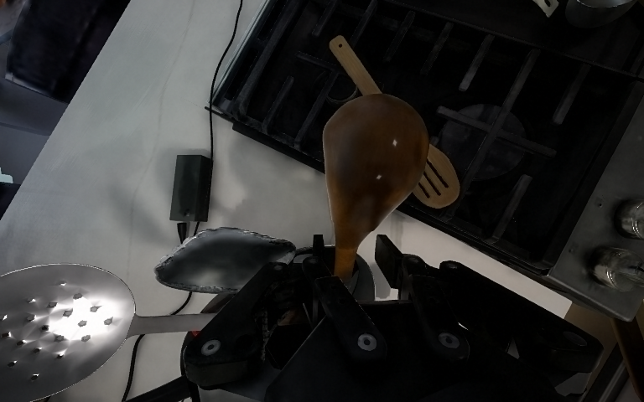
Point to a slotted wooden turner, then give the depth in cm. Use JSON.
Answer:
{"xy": [435, 154], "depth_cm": 29.4}

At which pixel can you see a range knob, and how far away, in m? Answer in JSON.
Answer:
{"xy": [622, 273], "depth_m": 0.255}

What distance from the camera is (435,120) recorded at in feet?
1.165

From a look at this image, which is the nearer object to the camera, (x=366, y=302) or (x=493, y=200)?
(x=366, y=302)

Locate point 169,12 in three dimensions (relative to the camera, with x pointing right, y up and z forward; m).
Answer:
(-0.307, 0.380, 0.443)

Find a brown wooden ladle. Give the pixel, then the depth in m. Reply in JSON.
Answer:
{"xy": [381, 177], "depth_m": 0.126}

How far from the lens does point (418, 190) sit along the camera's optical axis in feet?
0.963

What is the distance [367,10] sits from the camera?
0.339 m

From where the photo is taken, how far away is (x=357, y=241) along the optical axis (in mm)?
167

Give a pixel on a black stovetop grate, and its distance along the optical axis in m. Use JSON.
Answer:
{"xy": [570, 213], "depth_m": 0.264}

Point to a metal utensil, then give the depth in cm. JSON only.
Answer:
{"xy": [49, 374], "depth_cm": 14.2}

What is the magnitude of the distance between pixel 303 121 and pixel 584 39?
0.403m

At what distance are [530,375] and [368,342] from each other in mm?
49

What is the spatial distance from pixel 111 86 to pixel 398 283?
0.638 m

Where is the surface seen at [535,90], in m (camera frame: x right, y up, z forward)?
(0.341, 0.176, 0.351)

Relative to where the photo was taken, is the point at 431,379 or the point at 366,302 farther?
the point at 366,302

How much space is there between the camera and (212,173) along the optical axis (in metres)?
0.387

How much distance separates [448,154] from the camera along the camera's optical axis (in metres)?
0.325

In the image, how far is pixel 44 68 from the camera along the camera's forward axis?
51.7cm

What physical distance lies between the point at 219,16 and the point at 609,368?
1.920 m

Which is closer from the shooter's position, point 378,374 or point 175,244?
point 378,374

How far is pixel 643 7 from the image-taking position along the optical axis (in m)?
0.283
